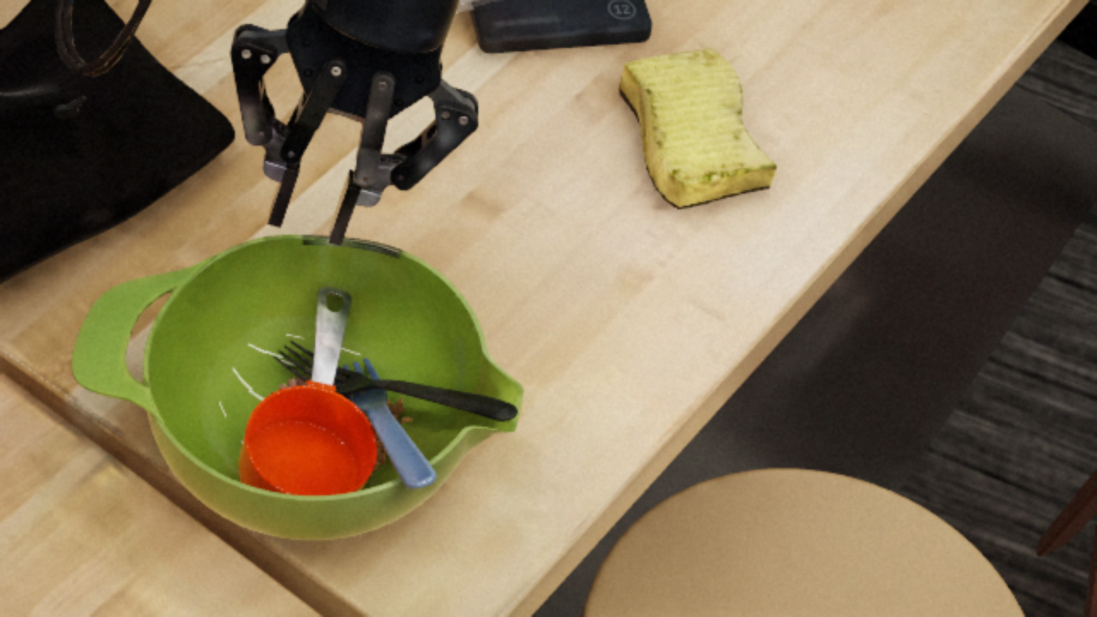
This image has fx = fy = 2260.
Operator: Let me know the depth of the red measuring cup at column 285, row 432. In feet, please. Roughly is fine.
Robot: The camera is separated from the red measuring cup at column 285, row 432 by 4 feet.
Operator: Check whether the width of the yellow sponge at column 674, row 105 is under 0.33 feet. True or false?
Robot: True
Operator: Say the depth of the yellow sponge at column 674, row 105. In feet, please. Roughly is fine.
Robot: The yellow sponge at column 674, row 105 appears at a camera distance of 5 feet.
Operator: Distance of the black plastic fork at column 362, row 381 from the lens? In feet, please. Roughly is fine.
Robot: The camera depth at the black plastic fork at column 362, row 381 is 4 feet.
